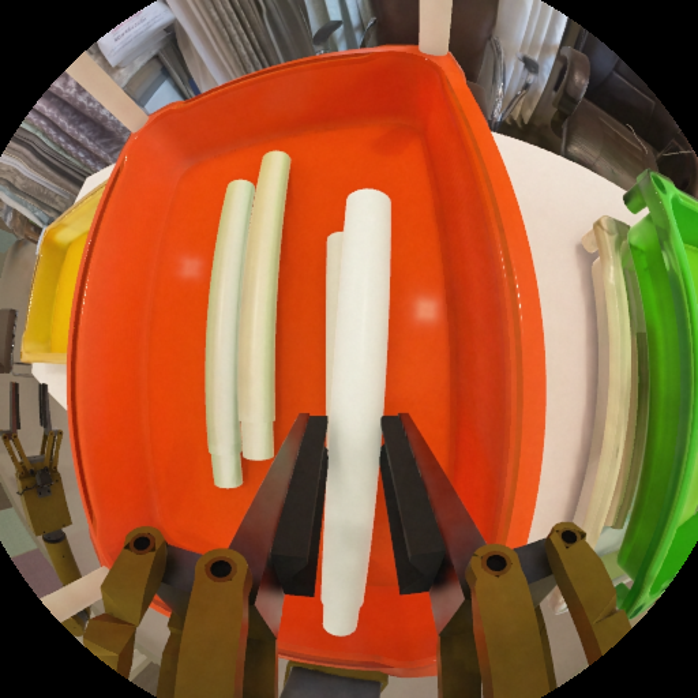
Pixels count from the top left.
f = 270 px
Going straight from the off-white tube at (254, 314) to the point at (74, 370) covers one hundred sixty-three millimetres.
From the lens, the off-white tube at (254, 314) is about one hundred sixty-two millimetres away.
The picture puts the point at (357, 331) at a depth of one hundred five millimetres.
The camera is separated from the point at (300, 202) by one hundred ninety-three millimetres.
